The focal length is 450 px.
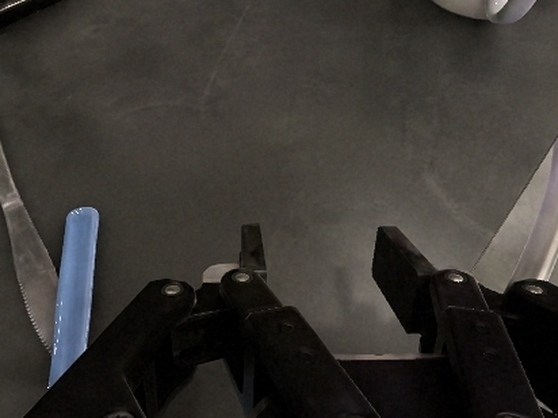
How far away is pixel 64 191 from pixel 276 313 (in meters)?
0.20

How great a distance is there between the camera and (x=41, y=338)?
0.20 meters

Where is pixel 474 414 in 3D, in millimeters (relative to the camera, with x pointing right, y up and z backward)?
(32, -34, -77)

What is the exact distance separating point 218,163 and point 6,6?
206 mm

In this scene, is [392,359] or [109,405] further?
[392,359]

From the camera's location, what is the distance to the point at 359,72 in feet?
1.08

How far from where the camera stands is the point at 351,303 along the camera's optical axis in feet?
0.75

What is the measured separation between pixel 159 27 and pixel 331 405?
33.0cm

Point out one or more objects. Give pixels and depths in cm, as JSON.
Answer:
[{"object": "blue plastic fork", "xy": [75, 314], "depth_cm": 20.7}, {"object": "silver knife", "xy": [37, 284], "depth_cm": 21.6}]

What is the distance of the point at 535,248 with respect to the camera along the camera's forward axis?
0.36 m

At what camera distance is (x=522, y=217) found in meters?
1.36

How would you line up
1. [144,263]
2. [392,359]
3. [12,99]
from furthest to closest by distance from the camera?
[12,99] → [144,263] → [392,359]

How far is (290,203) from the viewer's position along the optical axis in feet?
0.85

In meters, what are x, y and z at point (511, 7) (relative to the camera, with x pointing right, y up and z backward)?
(0.156, 0.136, -0.320)

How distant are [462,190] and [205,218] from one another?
5.97 inches

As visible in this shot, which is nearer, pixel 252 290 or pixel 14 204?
pixel 252 290

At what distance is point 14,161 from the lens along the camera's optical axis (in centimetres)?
26.0

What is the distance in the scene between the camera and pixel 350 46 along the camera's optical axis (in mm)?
344
